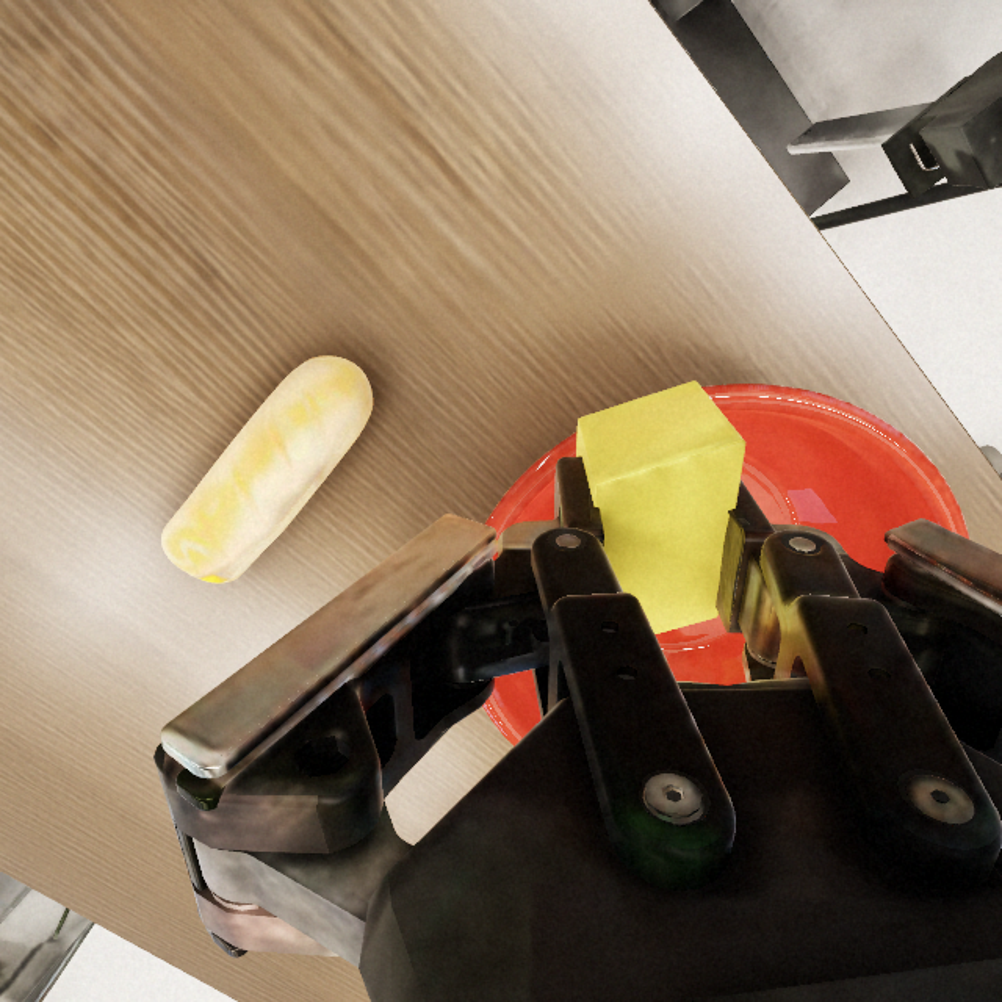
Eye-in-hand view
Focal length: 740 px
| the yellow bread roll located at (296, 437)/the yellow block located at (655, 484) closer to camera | yellow block |
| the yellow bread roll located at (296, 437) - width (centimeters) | 3.1 |
